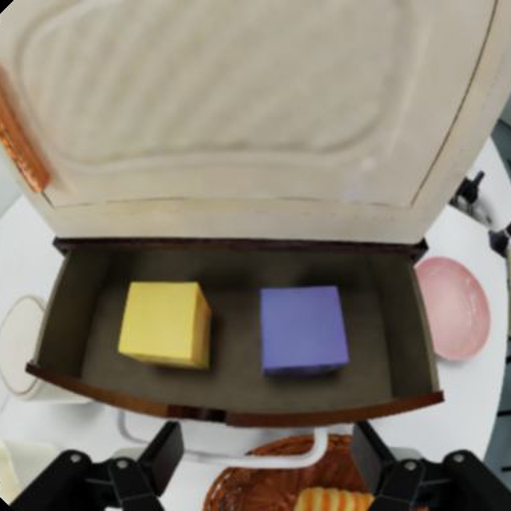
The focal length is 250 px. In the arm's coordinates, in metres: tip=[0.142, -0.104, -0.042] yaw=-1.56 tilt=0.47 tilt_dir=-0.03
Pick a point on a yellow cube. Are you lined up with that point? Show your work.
Yellow cube: pixel (178, 332)
Spot straight below the gripper: (266, 427)
Error right in the picture ~ -0.062 m
Error up in the picture ~ 0.062 m
Picture right, in the arm's axes = (cos(yaw), sin(yaw)) = (cos(-1.56), sin(-1.56)) = (0.011, -1.000)
Picture up, in the arm's axes = (-sin(yaw), cos(yaw)) = (1.000, 0.011)
Move = error right * picture right + error up * picture up = -0.062 * (0.011, -1.000) + 0.062 * (1.000, 0.011) = (0.061, 0.063) m
Goal = tip + move = (0.142, -0.104) + (0.061, 0.063) = (0.203, -0.041) m
Distance to move = sqrt(0.061**2 + 0.063**2) = 0.088 m
Lined up (within 0.02 m)? 0.088 >= 0.02, so no
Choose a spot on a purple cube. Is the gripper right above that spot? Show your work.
Purple cube: pixel (296, 334)
Spot straight below the gripper: (266, 427)
Error right in the picture ~ 0.021 m
Error up in the picture ~ 0.063 m
Picture right, in the arm's axes = (cos(yaw), sin(yaw)) = (cos(-1.56), sin(-1.56)) = (0.011, -1.000)
Picture up, in the arm's axes = (-sin(yaw), cos(yaw)) = (1.000, 0.011)
Move = error right * picture right + error up * picture up = 0.021 * (0.011, -1.000) + 0.063 * (1.000, 0.011) = (0.063, -0.020) m
Goal = tip + move = (0.142, -0.104) + (0.063, -0.020) = (0.205, -0.124) m
Distance to move = sqrt(0.063**2 + (-0.020)**2) = 0.066 m
Lined up (within 0.02 m)? 0.066 >= 0.02, so no
